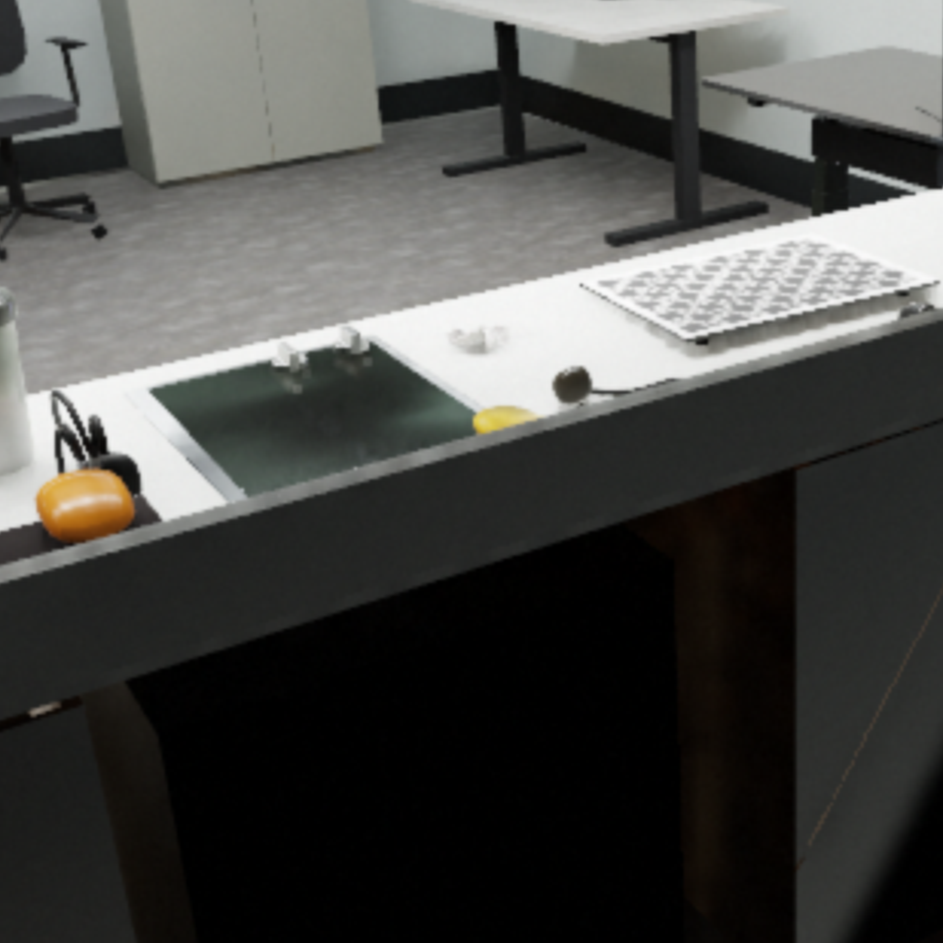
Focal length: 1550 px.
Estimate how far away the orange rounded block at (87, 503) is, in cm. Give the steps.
Actual span ~ 7.9 cm
Edges: (40, 520), (127, 490)
Span in pixels = sqrt((127 - 40)**2 + (520 - 490)**2) = 92 px
Depth = focal length * actual span / span in pixels = 1550 * 7.9 / 92 = 133.1 cm
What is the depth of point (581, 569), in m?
1.688
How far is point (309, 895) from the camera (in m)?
1.582
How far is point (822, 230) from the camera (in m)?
2.302
